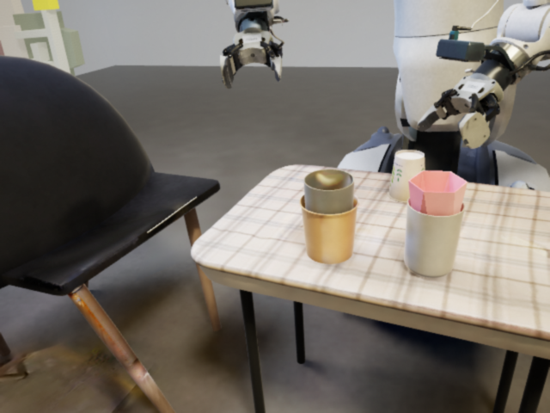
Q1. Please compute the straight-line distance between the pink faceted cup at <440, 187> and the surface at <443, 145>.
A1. 770 millimeters.

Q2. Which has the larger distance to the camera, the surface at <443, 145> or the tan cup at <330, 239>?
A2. The surface at <443, 145>.

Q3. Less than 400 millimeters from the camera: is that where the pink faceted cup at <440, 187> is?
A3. Nope.

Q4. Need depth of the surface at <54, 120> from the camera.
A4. 923 millimeters.

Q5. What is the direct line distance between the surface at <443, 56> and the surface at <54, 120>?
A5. 757 millimeters.

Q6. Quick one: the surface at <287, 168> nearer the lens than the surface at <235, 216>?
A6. Nope.

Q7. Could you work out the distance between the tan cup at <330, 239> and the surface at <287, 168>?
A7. 402 millimeters.

